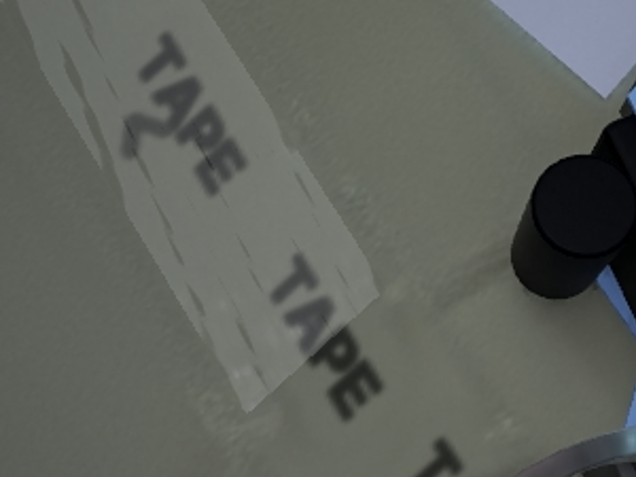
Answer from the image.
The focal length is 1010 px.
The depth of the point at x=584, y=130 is 30 cm.
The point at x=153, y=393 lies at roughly 29 cm from the camera.
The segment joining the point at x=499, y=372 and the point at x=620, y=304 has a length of 4 cm.
